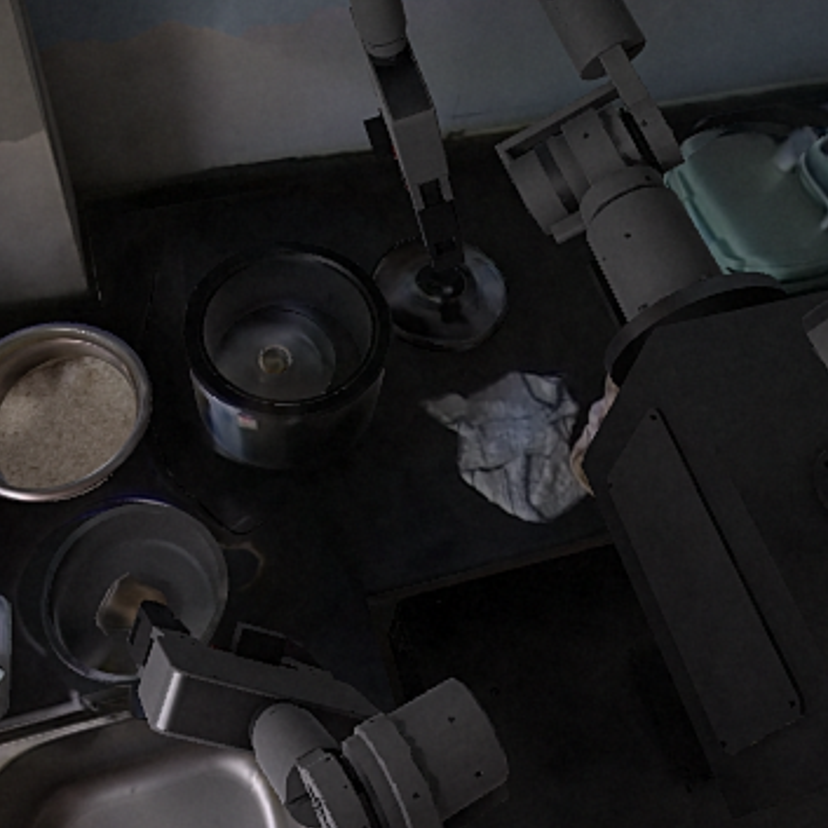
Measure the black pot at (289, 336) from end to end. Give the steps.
Real span ≈ 27.1 cm
Endpoints: (250, 464), (310, 244)
Span in pixels = √((310 - 250)² + (464 - 244)²) = 228 px
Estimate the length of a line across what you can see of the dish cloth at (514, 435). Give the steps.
Real span ≈ 21.3 cm
Endpoints: (473, 371), (564, 511)
Span in pixels = √((564 - 473)² + (511 - 371)²) = 167 px
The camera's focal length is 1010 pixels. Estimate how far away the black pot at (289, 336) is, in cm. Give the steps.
Distance = focal length · real span / span in pixels = 1010 · 27.1 / 228 = 120.0 cm
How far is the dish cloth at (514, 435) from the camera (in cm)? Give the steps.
Distance = focal length · real span / span in pixels = 1010 · 21.3 / 167 = 128.8 cm
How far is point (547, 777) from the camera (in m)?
1.39
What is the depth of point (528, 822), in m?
1.35
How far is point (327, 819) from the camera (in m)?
0.58
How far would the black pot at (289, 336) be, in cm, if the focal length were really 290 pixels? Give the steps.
Distance = focal length · real span / span in pixels = 290 · 27.1 / 228 = 34.5 cm
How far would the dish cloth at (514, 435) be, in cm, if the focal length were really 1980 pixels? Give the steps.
Distance = focal length · real span / span in pixels = 1980 · 21.3 / 167 = 252.5 cm
